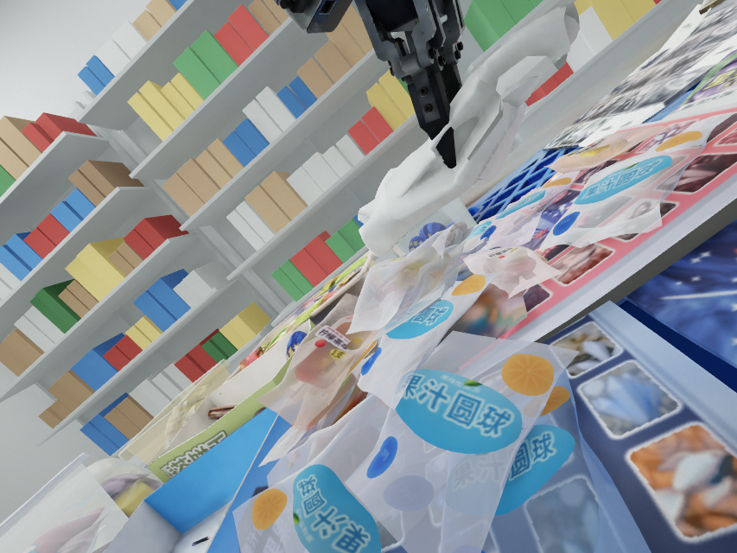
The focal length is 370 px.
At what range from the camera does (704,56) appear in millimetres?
511

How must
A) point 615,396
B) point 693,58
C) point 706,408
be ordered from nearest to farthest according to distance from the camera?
1. point 706,408
2. point 615,396
3. point 693,58

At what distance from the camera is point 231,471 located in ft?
1.409

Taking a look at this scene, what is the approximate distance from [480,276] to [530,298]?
0.108ft

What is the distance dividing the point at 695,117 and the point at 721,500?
0.274m

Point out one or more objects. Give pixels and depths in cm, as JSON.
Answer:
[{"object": "jelly packet", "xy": [508, 257], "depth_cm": 25.5}, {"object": "white cloth", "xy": [414, 181], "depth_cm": 26.5}, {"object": "blue label candy packet", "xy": [462, 475], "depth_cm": 14.9}, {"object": "clear snack packet", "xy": [656, 171], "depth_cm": 21.1}]

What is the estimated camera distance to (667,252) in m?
0.194

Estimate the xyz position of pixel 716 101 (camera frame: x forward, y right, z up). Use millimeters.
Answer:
(373, 369, 185)

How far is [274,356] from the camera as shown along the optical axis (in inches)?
22.05

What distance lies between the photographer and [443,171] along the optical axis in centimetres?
25.9

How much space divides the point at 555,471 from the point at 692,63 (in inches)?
26.92

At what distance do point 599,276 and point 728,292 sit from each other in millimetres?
53

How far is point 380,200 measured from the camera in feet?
0.975

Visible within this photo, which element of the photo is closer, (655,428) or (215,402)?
(655,428)

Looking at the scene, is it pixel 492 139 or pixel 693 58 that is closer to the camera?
pixel 492 139

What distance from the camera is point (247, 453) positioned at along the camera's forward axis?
42.0 cm

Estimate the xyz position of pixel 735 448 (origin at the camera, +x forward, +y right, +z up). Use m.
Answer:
(0.112, 0.117, -0.054)

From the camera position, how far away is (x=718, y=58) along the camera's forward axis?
46.9cm
